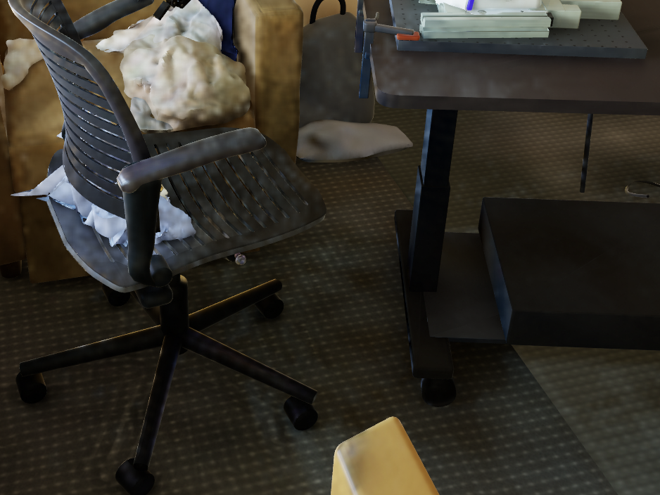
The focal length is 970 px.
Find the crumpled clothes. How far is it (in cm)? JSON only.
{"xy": [189, 93], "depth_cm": 212.0}
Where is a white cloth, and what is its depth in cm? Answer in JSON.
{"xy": [17, 50], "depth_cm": 239.6}
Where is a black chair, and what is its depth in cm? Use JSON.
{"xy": [119, 271], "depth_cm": 165.8}
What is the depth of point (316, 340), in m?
2.227
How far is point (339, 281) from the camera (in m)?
2.418
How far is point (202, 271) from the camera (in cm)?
244.0
